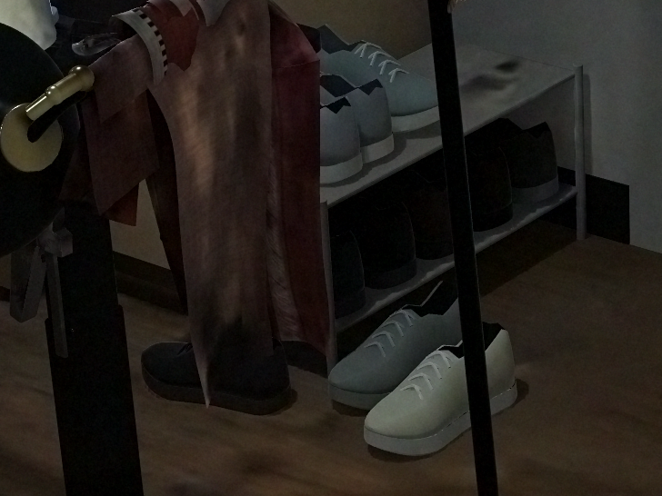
Input: Does pixel <50, 193> fall at a range of less than 1 metre from the camera? Answer yes or no.
Output: No
Input: depth of the red striped cloth near <215, 188>
Output: Approx. 2.18 metres
Input: For this image, determine the depth of pixel <53, 464>.
Output: Approx. 3.80 metres
Input: I want the one farther from the camera, pixel <92, 302> or pixel <586, 450>.
Output: Pixel <586, 450>
Input: For this image, determine the depth of pixel <346, 142>.
Output: Approx. 3.86 metres
Input: How far is pixel <564, 454> from me, looking through this camera?
Output: Approx. 3.73 metres
Input: What's the range from the camera to pixel <324, 485>?
Output: Approx. 3.70 metres
